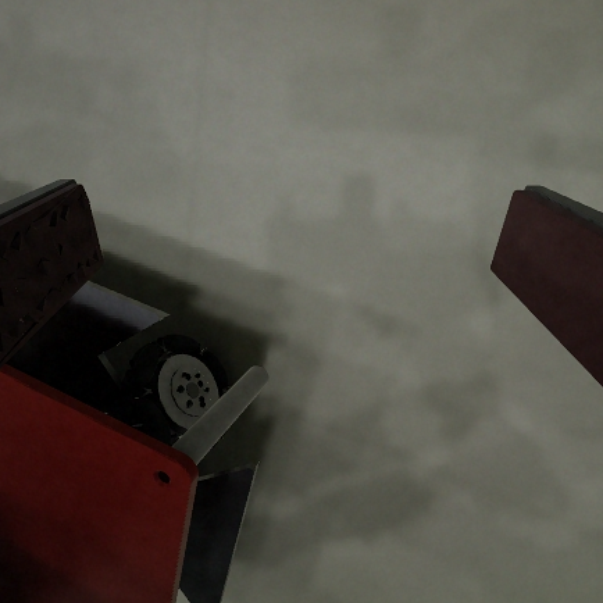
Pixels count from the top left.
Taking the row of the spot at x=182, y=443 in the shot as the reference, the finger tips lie above it.
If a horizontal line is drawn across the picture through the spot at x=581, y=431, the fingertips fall above it.
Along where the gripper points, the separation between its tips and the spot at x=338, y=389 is 27.0 centimeters.
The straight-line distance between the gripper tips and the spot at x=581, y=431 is 43.3 centimeters.
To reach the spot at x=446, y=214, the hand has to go right.
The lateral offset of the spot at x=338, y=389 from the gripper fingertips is 5.0 centimeters right.
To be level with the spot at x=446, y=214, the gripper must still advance 27.7 centimeters.
